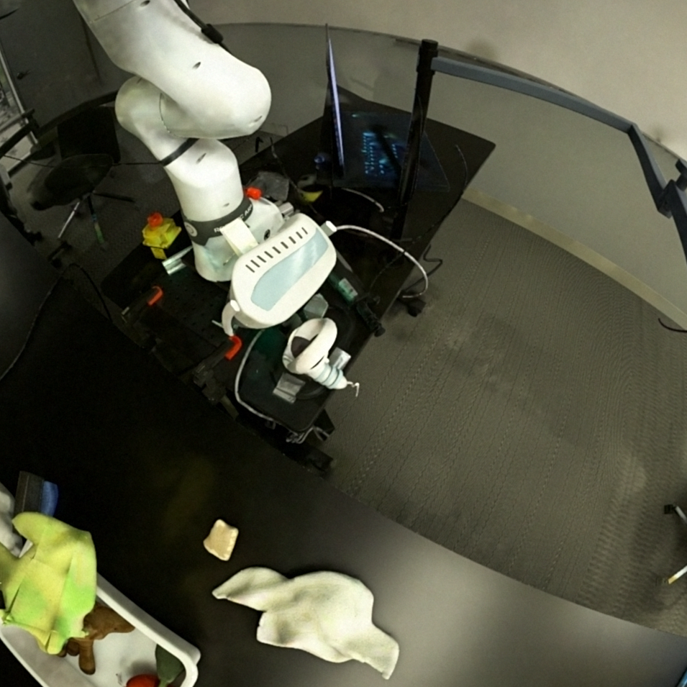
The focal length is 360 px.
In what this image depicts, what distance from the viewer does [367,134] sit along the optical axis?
2.301ft

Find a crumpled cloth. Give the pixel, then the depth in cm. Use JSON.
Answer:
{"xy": [323, 601], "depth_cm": 43.2}

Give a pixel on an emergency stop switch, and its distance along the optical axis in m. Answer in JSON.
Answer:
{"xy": [166, 243], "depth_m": 0.697}

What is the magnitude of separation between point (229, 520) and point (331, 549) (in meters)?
0.175

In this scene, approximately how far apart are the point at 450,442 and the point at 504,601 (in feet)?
2.924

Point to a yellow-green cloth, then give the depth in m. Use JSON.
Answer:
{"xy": [48, 603], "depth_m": 0.231}

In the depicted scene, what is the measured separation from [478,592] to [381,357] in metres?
1.113

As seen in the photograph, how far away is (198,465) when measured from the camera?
57.6cm

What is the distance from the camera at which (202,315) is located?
65.4 cm

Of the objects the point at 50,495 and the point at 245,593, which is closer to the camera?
the point at 245,593

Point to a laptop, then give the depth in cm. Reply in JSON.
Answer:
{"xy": [365, 158], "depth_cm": 64.7}

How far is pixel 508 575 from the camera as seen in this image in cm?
107.0

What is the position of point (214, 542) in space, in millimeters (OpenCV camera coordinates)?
(-209, 324, 500)

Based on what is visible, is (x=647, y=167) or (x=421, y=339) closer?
(x=647, y=167)

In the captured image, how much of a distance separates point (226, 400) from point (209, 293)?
0.218 metres

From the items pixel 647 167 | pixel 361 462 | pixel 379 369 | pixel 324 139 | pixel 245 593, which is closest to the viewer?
pixel 647 167

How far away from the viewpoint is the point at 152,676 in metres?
0.341

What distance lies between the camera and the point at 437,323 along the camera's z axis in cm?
162.8

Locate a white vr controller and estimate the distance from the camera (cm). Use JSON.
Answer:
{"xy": [313, 357], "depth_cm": 46.1}

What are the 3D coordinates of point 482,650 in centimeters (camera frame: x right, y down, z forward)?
(23.5, 51.8, 42.1)

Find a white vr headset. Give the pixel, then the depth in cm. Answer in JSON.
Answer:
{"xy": [296, 259], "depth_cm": 46.8}

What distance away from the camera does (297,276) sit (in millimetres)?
468

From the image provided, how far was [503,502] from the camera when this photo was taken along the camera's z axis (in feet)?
4.001
